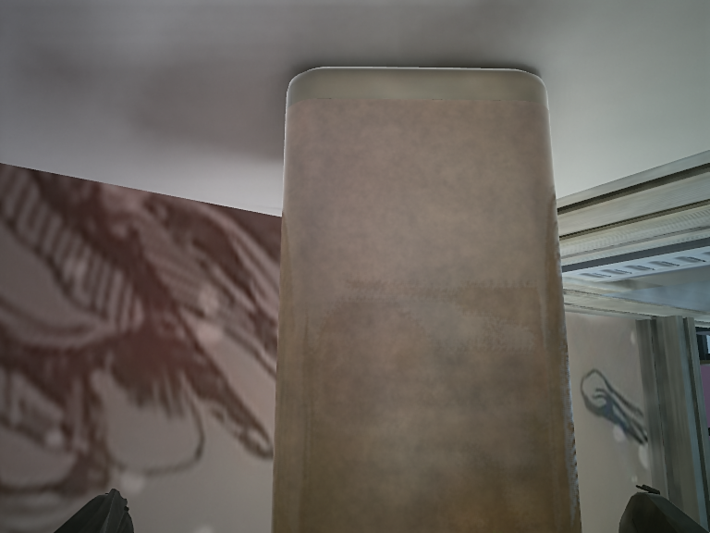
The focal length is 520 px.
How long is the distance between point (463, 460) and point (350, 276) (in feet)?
0.104

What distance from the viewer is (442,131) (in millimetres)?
86

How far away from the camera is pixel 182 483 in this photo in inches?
8.23

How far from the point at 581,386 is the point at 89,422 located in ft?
1.017

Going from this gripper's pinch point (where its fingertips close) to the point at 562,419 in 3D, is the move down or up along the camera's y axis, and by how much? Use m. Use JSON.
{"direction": "up", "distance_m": 0.023}

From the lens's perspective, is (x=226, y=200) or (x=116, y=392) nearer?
(x=226, y=200)

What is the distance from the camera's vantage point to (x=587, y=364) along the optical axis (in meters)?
0.372

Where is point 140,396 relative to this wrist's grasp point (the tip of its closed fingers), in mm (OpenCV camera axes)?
(-88, 5, 109)

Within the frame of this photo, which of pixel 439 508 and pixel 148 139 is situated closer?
pixel 439 508

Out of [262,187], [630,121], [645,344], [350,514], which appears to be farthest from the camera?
[645,344]

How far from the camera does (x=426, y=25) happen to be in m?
0.080

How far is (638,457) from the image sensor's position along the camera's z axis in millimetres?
385

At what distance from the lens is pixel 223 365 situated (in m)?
0.226

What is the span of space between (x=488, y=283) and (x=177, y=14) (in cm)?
6.2

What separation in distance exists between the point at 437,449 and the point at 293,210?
4.3 cm

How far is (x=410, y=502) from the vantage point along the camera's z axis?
74mm

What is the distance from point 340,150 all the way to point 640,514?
8.2 cm

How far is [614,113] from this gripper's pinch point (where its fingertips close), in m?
0.092

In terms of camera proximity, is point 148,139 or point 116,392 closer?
point 148,139

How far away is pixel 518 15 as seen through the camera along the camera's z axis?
0.255 feet

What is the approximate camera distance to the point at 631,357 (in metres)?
0.402

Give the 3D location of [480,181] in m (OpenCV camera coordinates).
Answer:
(0.020, -0.014, 0.085)

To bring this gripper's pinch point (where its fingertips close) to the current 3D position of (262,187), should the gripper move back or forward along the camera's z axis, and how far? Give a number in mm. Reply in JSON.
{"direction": "forward", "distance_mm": 52}

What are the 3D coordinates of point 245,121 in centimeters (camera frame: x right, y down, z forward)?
(-2.3, -3.1, 11.1)

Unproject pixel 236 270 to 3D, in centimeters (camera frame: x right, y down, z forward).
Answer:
(-5.4, 0.2, 23.6)

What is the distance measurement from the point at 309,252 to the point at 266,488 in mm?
180

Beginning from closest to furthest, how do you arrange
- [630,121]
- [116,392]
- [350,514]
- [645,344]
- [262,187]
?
[350,514] < [630,121] < [262,187] < [116,392] < [645,344]
